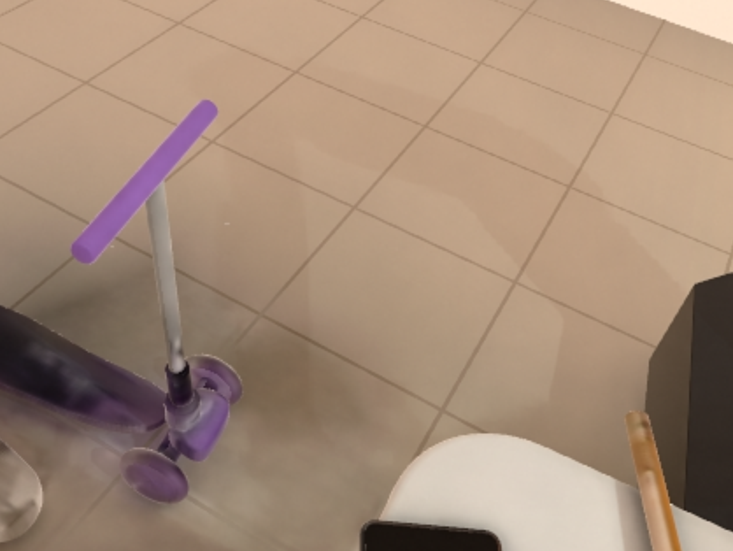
Input: what is distance of the spot at <463, 437> to the camera
[centimetres] Leave out the unit.
Output: 62.7
Input: At what distance from the camera does the purple scooter at <4, 348> appear (centimetres)? Leave out the unit.
Output: 141.1
Input: How far back from the lens is the spot at <4, 344> (centimetres)? Leave out the unit.
Output: 141.5
Input: What is the direct line distance between the purple scooter at <4, 348> and the feather duster at <670, 546> (centimetres)? Leave out the unit.
Output: 116.2
Input: How far from the camera would you say the spot at <195, 364> is (centimetres)? Leave out the unit.
Output: 140.5
Input: How far into the scene is the feather duster at <670, 546>, counting from the camera (centimetres)? Leave out the unit.
Output: 56.8
Input: Say how far the spot at <712, 529> is from the spot at <463, 437>. [centimetres] Leave out the unit.
Output: 17.4
Input: The spot at <712, 529> or the spot at <48, 395>, farther from camera?
Output: spot at <48, 395>
